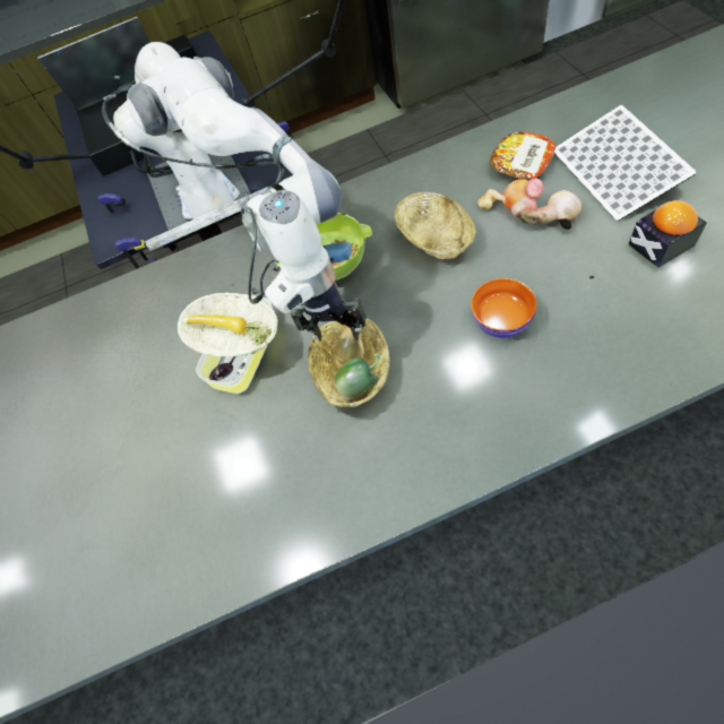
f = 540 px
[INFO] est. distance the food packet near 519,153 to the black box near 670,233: 0.45 metres
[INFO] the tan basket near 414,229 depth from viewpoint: 1.41 metres
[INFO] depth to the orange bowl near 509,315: 1.22 metres
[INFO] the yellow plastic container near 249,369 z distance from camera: 1.22 metres
